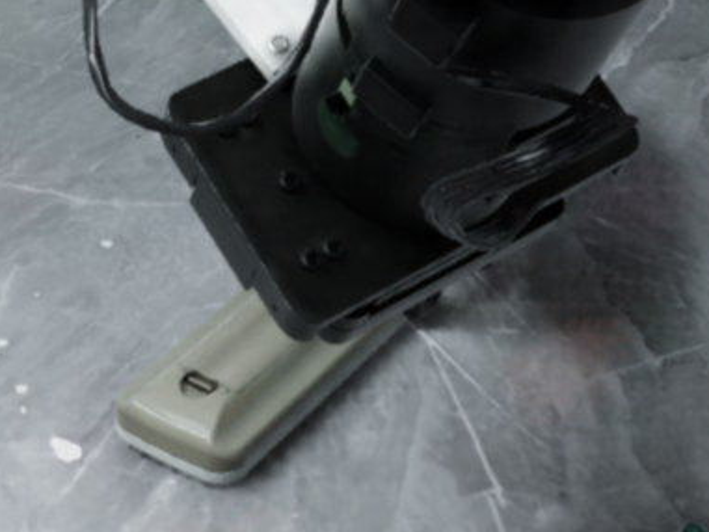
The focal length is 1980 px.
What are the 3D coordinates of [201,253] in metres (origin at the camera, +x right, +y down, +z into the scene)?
(-0.057, -0.005, 0.740)

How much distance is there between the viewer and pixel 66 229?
75.0 centimetres

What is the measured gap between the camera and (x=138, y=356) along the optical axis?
68.6 centimetres

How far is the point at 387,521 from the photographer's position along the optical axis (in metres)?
0.62

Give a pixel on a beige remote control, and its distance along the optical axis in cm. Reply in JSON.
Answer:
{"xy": [166, 434], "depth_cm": 62.7}

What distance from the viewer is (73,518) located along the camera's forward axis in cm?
61.6

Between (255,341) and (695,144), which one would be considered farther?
(695,144)

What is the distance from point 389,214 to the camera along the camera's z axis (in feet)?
1.49

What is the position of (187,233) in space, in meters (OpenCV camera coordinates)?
(-0.063, -0.012, 0.751)

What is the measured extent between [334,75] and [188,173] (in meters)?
0.05

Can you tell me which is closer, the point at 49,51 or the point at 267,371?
the point at 267,371

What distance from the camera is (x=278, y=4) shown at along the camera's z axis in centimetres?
47.4

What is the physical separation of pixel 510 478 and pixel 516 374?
0.183ft

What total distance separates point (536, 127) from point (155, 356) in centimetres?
29.4

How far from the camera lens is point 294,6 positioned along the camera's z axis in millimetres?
473

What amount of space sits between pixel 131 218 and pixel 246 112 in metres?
0.32

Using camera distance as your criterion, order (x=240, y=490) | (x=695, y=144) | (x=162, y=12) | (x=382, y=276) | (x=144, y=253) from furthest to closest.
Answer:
(x=162, y=12), (x=695, y=144), (x=144, y=253), (x=240, y=490), (x=382, y=276)

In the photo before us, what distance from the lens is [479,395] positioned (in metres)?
0.68
